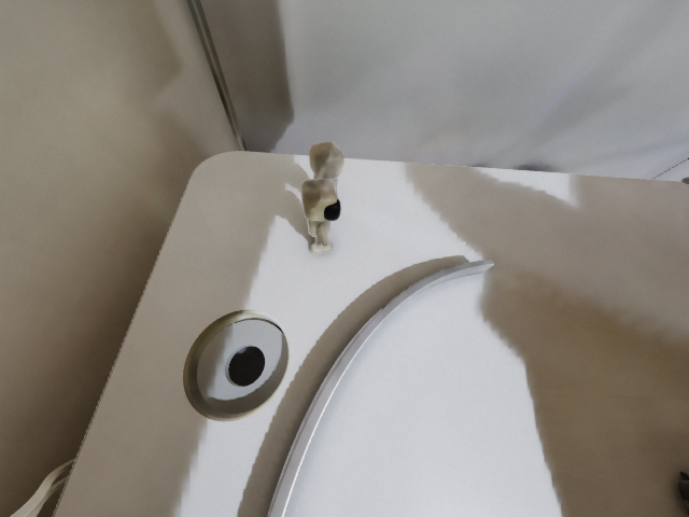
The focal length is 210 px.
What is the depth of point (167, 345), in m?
0.14
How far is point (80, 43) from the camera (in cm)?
13.9
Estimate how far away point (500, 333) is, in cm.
17.8
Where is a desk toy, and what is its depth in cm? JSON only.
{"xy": [326, 203], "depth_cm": 14.0}
